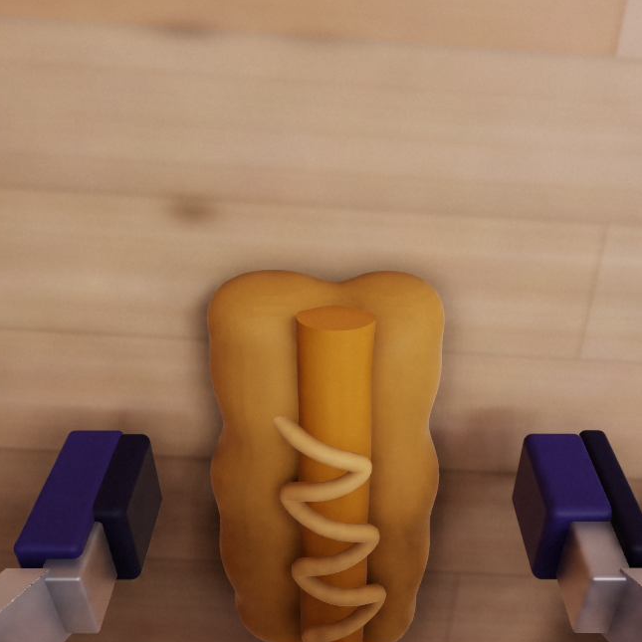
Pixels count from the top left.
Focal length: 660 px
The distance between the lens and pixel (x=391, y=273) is 14.6 centimeters.
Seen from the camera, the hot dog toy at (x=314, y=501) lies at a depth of 13.9 centimeters.
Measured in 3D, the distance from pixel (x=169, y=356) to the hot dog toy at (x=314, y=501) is 4.9 centimeters.
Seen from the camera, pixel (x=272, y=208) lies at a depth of 14.3 centimeters.
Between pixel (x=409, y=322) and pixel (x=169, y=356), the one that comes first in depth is pixel (x=409, y=322).
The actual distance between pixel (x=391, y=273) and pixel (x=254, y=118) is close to 4.4 centimeters.
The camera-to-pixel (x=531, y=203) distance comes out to 14.1 centimeters.
